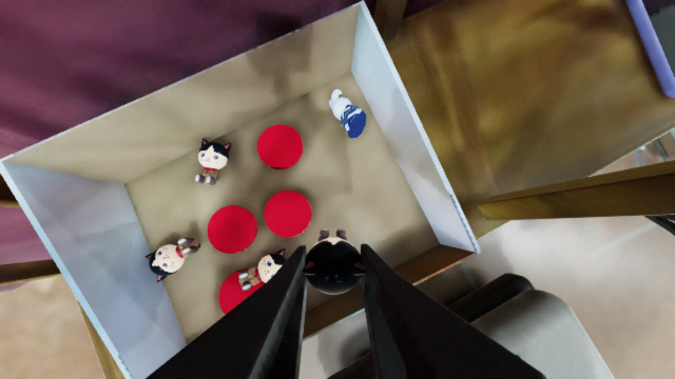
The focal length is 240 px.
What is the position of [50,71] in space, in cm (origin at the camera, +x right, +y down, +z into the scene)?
(-23.8, -9.8, 19.8)

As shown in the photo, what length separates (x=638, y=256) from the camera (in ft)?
1.99

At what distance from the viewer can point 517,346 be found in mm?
388

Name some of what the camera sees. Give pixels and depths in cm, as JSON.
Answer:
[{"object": "cat figurine", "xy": [329, 277], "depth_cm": 9.5}]

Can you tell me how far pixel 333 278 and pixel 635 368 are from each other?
94.0 centimetres

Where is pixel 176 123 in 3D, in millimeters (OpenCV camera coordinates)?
(-131, -54, 196)

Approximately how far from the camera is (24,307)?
1.834 ft

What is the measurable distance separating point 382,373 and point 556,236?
0.76 metres

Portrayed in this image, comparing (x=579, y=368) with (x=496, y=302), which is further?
(x=496, y=302)

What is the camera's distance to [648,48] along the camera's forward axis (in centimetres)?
26.7

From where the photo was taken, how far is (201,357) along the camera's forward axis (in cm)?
4.5

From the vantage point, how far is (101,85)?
0.23 metres

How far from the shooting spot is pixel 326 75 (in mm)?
241

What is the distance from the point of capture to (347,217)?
0.773 ft

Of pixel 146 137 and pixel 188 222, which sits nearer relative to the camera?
pixel 146 137

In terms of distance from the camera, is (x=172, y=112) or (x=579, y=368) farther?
(x=579, y=368)

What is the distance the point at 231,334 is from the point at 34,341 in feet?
2.94

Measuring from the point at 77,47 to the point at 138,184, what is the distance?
11.8 centimetres
